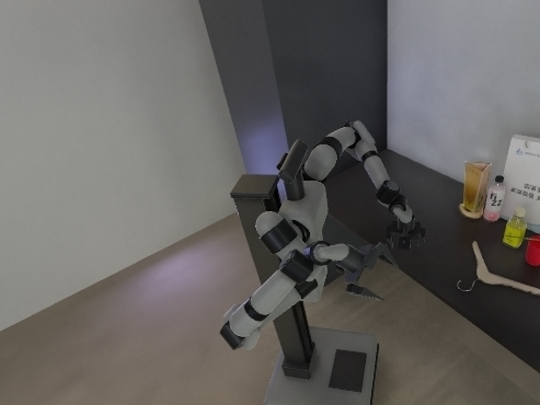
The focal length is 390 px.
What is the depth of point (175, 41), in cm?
233.6
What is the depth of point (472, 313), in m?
1.30
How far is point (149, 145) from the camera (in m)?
2.55
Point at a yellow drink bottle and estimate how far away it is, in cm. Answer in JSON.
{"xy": [519, 226], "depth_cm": 140.7}
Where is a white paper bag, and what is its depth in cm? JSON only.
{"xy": [528, 173], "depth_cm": 143.4}
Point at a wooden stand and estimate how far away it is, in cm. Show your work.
Location: (479, 175)
Edge pixels: (468, 218), (478, 162)
Size in the image = √((478 − 468)² + (218 − 162)²) = 57 px
True size ≈ 23.6 cm
Depth = focal length × true size / size in the image = 390 × 23.6 / 57 = 161.5 cm
